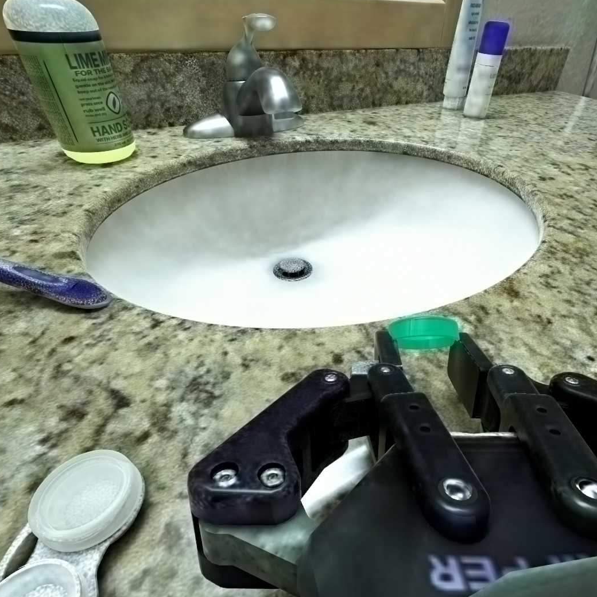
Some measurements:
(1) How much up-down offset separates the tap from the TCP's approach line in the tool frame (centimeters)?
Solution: up by 15.2
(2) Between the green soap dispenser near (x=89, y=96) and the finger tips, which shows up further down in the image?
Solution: the finger tips
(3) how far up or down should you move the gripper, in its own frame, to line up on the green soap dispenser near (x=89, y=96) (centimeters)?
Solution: up by 14.7
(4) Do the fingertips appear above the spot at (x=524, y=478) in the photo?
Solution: yes
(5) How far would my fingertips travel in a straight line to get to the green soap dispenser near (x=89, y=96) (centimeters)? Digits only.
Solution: 38.7
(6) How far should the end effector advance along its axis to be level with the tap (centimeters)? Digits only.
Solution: 35.7
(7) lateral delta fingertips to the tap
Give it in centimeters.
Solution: left by 15.8
